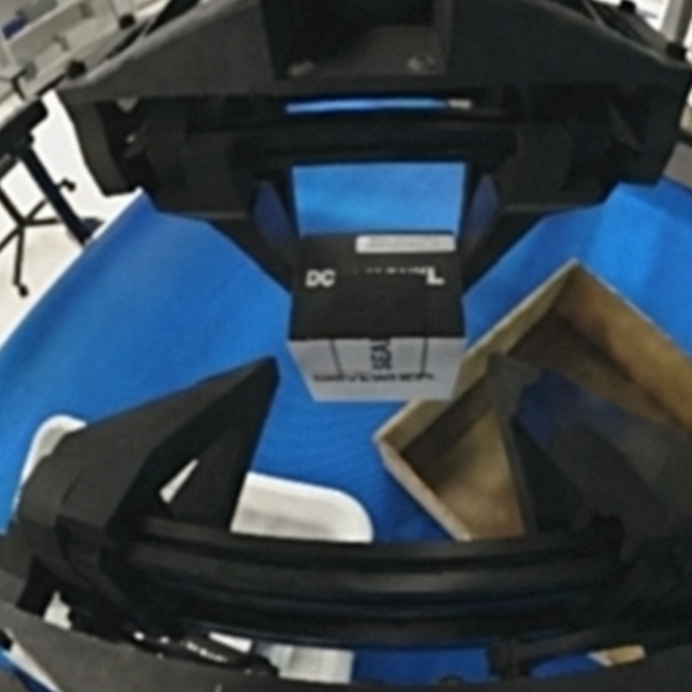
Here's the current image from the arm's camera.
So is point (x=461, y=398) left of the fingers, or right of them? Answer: right
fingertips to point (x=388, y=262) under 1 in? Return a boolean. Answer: false
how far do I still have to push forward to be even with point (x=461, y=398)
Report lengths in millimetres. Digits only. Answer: 144
